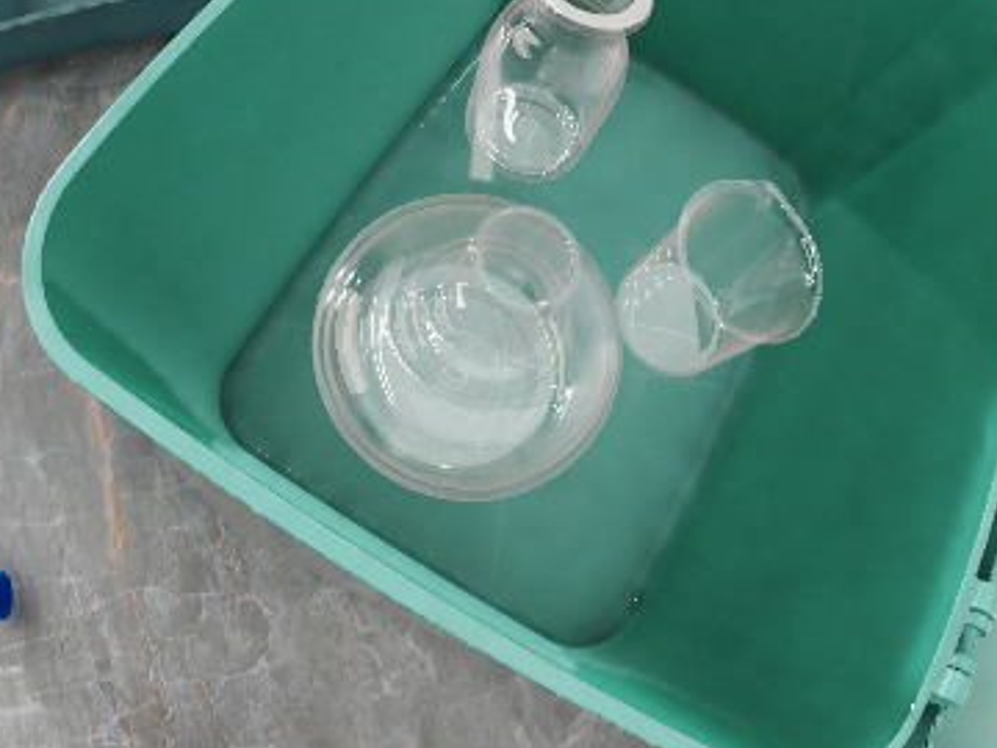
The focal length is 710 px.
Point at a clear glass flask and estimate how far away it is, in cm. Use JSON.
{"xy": [491, 322], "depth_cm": 13.2}
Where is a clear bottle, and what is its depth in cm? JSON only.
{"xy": [527, 117], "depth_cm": 19.2}
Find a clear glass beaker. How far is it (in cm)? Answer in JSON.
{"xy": [715, 256], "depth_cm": 21.2}
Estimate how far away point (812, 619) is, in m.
0.120
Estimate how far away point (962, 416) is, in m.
0.107
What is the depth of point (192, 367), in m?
0.171
